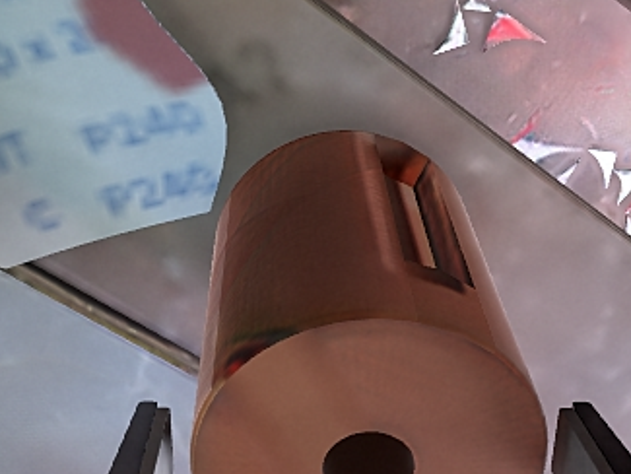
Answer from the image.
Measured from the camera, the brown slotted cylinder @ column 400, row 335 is 172 mm away.
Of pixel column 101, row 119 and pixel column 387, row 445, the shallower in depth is pixel column 387, row 445.
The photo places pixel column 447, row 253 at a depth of 217 mm.
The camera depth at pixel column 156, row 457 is 175 mm.
